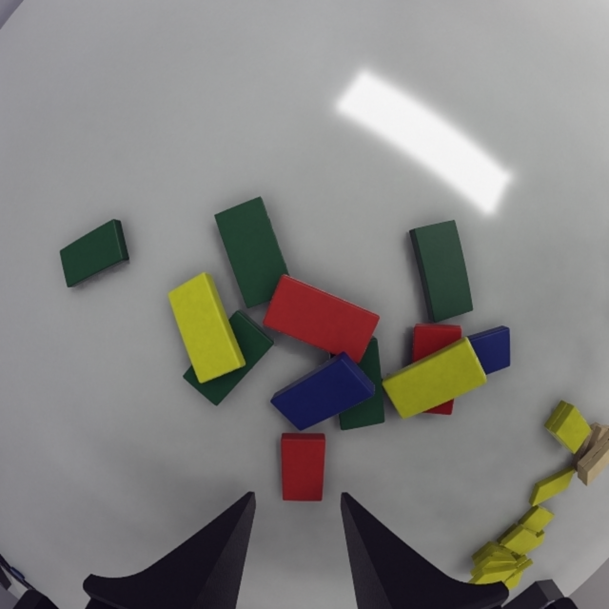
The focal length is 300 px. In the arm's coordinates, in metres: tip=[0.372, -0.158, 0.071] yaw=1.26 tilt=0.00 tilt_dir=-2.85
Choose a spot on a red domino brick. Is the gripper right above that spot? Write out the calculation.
Red domino brick: at (301, 454)
Spot straight below the gripper: (298, 474)
Error right in the picture ~ 0.001 m
Error up in the picture ~ 0.013 m
Picture right, in the arm's axes = (cos(yaw), sin(yaw)) = (cos(1.26), sin(1.26)) = (0.306, 0.952)
Picture up, in the arm's axes = (-sin(yaw), cos(yaw)) = (-0.952, 0.306)
Move = error right * picture right + error up * picture up = 0.001 * (0.306, 0.952) + 0.013 * (-0.952, 0.306) = (-0.012, 0.005) m
Target = tip + move = (0.372, -0.158) + (-0.012, 0.005) = (0.360, -0.153) m
Distance to move = sqrt((-0.012)**2 + 0.005**2) = 0.013 m
Lined up (within 0.02 m)? 0.013 < 0.02, so yes
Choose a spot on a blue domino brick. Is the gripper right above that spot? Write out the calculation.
Blue domino brick: at (317, 389)
Spot straight below the gripper: (298, 474)
Error right in the picture ~ 0.008 m
Error up in the picture ~ 0.052 m
Picture right, in the arm's axes = (cos(yaw), sin(yaw)) = (cos(1.26), sin(1.26)) = (0.306, 0.952)
Picture up, in the arm's axes = (-sin(yaw), cos(yaw)) = (-0.952, 0.306)
Move = error right * picture right + error up * picture up = 0.008 * (0.306, 0.952) + 0.052 * (-0.952, 0.306) = (-0.047, 0.024) m
Target = tip + move = (0.372, -0.158) + (-0.047, 0.024) = (0.325, -0.134) m
Distance to move = sqrt((-0.047)**2 + 0.024**2) = 0.053 m
Lined up (within 0.02 m)? 0.053 >= 0.02, so no
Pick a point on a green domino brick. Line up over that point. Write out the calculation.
Green domino brick: at (110, 242)
Spot straight below the gripper: (298, 474)
Error right in the picture ~ -0.089 m
Error up in the picture ~ 0.115 m
Picture right, in the arm's axes = (cos(yaw), sin(yaw)) = (cos(1.26), sin(1.26)) = (0.306, 0.952)
Picture up, in the arm's axes = (-sin(yaw), cos(yaw)) = (-0.952, 0.306)
Move = error right * picture right + error up * picture up = -0.089 * (0.306, 0.952) + 0.115 * (-0.952, 0.306) = (-0.137, -0.050) m
Target = tip + move = (0.372, -0.158) + (-0.137, -0.050) = (0.235, -0.208) m
Distance to move = sqrt((-0.137)**2 + (-0.050)**2) = 0.146 m
Lined up to begin with (within 0.02 m)? 0.146 >= 0.02, so no
